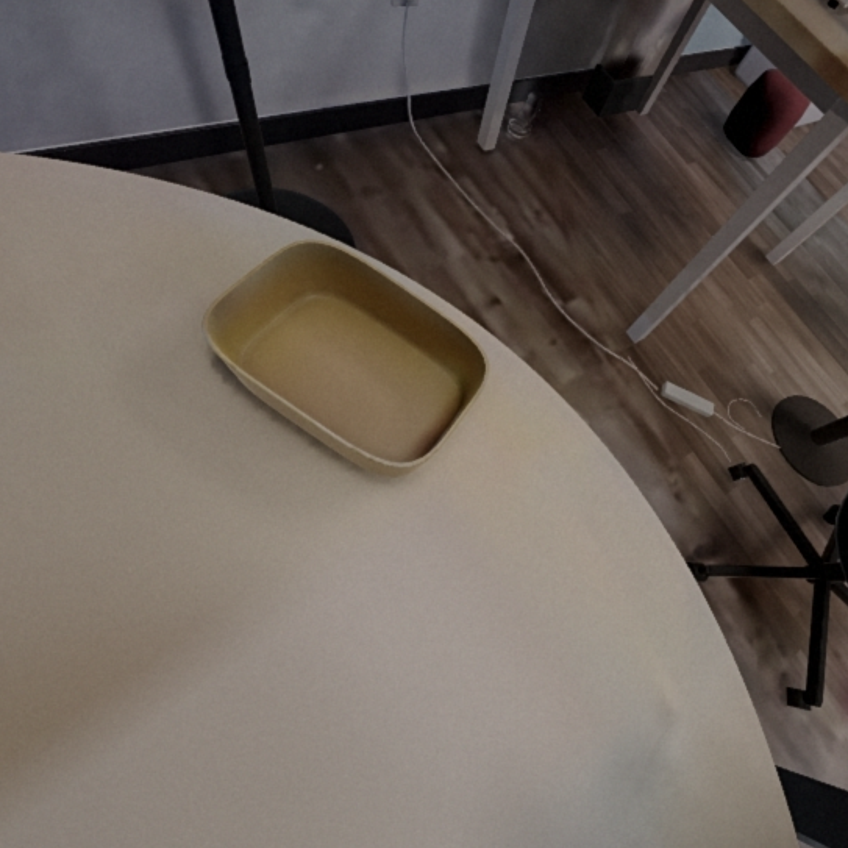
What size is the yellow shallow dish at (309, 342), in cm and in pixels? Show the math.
Physical size ≈ 17.3 cm
Edges: (240, 278), (455, 429)
Size in the image = √((455 − 240)² + (429 − 278)²) = 263 px
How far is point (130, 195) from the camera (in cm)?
33.0
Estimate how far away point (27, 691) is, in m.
0.22
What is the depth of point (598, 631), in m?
0.30
